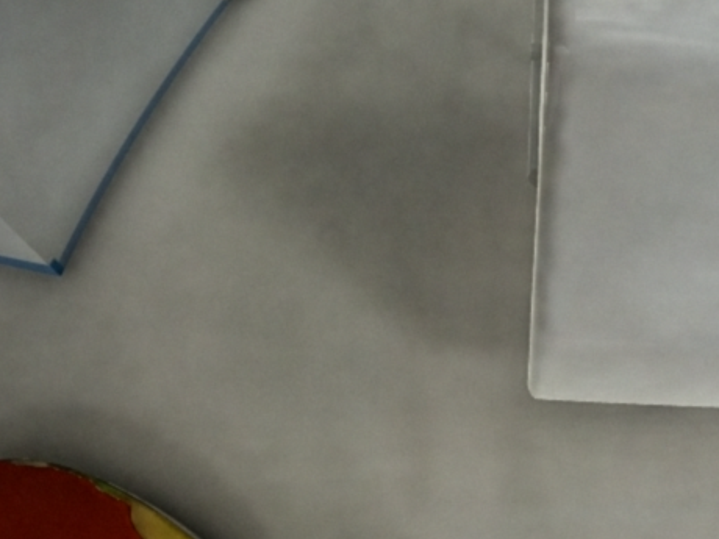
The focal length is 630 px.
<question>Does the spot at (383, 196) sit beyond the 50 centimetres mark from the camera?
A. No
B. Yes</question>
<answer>A</answer>
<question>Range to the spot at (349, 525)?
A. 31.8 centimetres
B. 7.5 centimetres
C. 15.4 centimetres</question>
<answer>C</answer>
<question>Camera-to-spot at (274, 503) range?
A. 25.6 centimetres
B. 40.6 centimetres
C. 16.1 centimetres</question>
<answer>C</answer>
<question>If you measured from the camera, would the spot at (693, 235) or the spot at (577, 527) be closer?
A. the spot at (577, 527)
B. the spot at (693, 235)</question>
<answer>B</answer>
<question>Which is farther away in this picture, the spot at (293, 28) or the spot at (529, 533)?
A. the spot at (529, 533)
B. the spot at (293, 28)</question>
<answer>B</answer>
